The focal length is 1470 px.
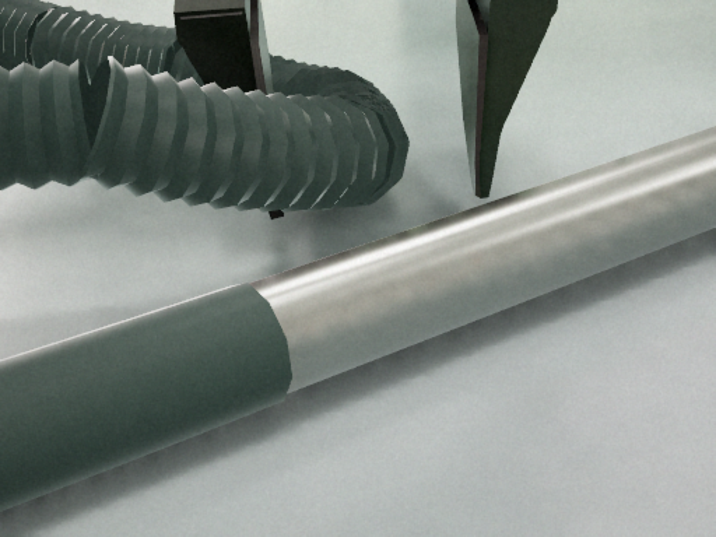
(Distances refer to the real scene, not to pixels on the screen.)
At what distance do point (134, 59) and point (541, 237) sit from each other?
26.5 cm

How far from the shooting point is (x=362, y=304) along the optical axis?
0.387 meters

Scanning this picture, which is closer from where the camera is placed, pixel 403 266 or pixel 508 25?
pixel 403 266

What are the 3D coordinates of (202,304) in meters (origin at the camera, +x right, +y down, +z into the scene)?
(-0.039, 0.009, 0.372)

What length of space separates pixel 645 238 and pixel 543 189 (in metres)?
0.036

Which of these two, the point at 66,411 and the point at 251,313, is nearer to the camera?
the point at 66,411

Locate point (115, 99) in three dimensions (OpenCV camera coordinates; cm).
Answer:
(-6.6, -4.6, 39.8)

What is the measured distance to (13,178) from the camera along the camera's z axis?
40.6 cm

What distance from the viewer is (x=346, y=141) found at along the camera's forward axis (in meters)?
0.445

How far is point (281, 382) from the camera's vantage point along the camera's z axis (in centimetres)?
37.5

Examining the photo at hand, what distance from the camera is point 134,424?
0.352 m

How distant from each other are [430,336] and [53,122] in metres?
0.118

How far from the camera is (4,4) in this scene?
0.683m

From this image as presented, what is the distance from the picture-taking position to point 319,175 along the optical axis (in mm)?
439

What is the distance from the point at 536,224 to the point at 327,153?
0.217ft

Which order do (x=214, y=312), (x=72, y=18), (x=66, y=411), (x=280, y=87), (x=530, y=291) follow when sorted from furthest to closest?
1. (x=72, y=18)
2. (x=280, y=87)
3. (x=530, y=291)
4. (x=214, y=312)
5. (x=66, y=411)

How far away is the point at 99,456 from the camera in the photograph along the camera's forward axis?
350 mm
